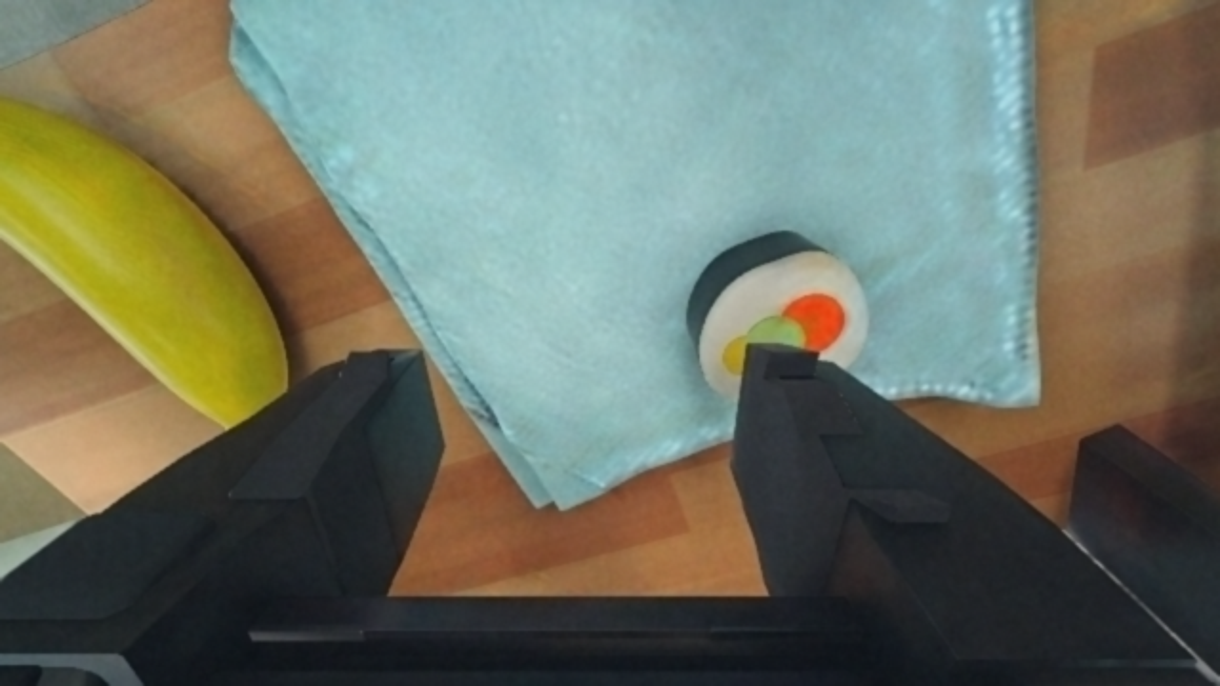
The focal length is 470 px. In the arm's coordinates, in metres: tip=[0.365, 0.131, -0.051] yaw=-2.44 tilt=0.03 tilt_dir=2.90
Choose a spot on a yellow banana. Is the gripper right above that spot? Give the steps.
Yellow banana: pixel (81, 180)
Spot straight below the gripper: (592, 301)
Offset right in the image ≈ -0.106 m
Offset up in the image ≈ 0.032 m
Image right, in the arm's axes = (cos(yaw), sin(yaw)) = (cos(-2.44), sin(-2.44)) = (-0.764, -0.645)
Image up, in the arm's axes = (-sin(yaw), cos(yaw)) = (0.645, -0.764)
Move = offset right · image right + offset up · image up = -0.106 · (-0.764, -0.645) + 0.032 · (0.645, -0.764) = (0.102, 0.044) m
Goal = tip + move = (0.365, 0.131) + (0.102, 0.044) = (0.467, 0.175) m
Length of the move = √(0.102² + 0.044²) = 0.111 m
Lined up (within 0.02 m)? 0.111 ≥ 0.02, so no
